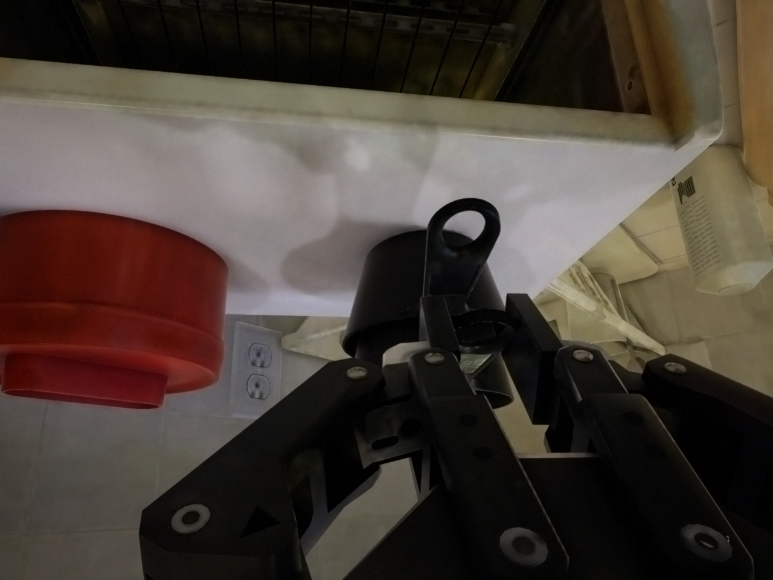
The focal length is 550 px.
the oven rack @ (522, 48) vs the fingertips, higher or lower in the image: higher
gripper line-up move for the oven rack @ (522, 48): right: 6 cm, then up: 8 cm
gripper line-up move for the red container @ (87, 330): left: 15 cm, then down: 2 cm
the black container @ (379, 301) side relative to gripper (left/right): left
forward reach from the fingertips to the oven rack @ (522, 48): 20 cm
